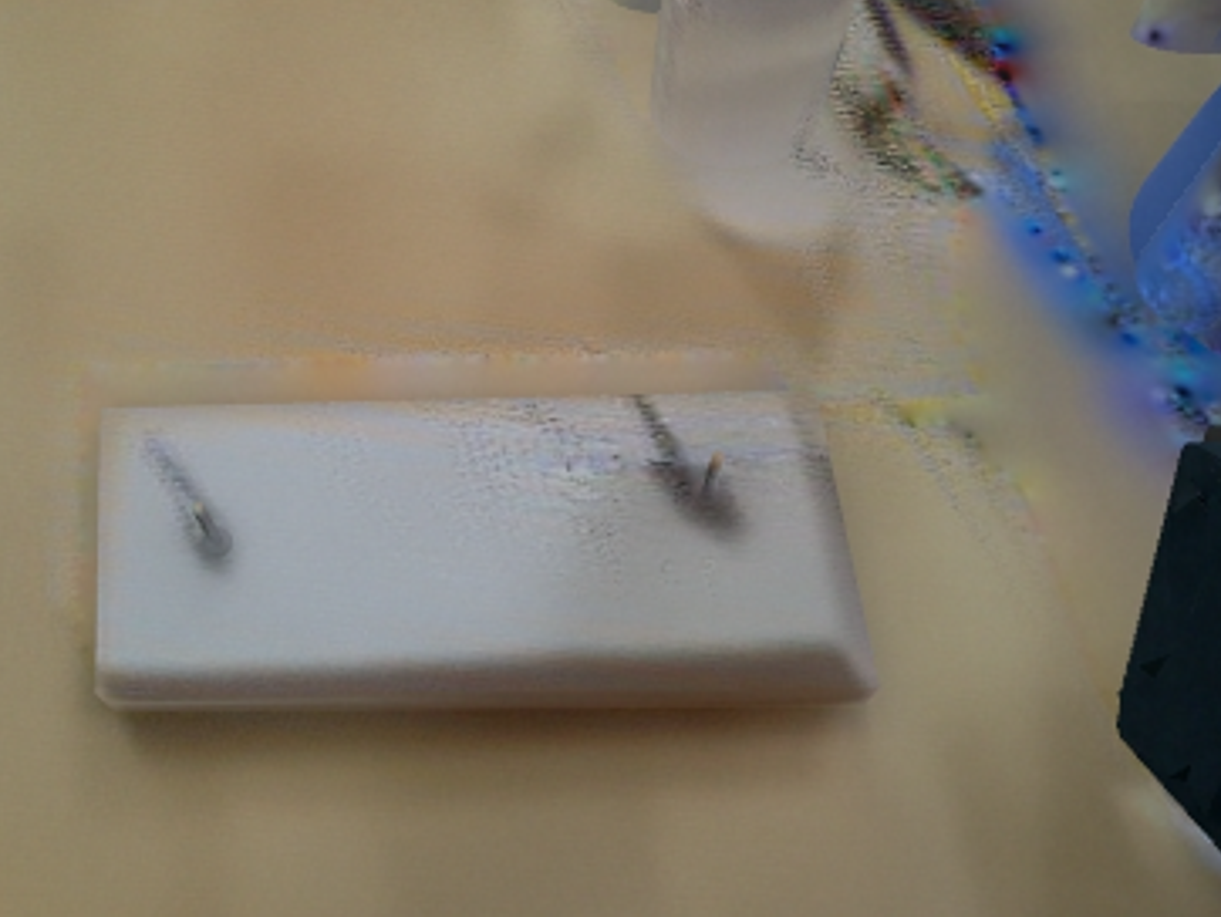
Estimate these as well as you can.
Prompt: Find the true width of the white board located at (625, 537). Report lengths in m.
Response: Approximately 0.095 m.

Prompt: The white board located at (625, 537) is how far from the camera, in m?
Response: Roughly 0.327 m.

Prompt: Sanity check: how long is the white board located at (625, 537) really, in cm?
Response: Roughly 21.7 cm.

